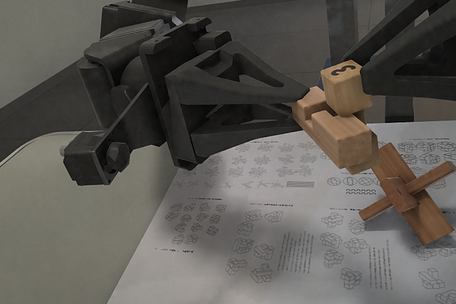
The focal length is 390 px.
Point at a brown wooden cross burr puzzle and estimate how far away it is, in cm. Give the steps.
Location: (398, 195)
Edges: (388, 177), (409, 208)
Apparent size = sqrt((409 - 388)**2 + (208 - 177)**2) = 37 px
True size ~ 2.8 cm
Depth = focal length * true size / apparent size = 390 * 2.8 / 37 = 29.5 cm
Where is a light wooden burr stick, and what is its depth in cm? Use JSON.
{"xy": [348, 78], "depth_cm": 19.6}
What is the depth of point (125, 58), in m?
0.309
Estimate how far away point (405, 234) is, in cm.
35.0
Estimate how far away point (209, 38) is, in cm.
28.1
